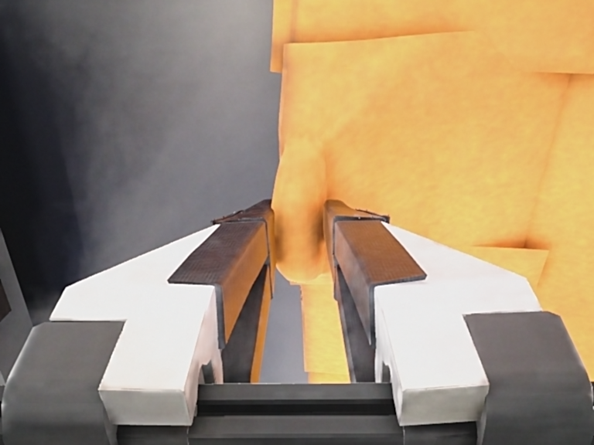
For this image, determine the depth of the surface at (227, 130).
9.2 inches.
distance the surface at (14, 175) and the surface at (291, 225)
7.5 inches.
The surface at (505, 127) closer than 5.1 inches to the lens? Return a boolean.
False
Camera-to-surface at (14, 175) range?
11.3 inches.
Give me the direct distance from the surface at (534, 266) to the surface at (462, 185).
1.7 inches.
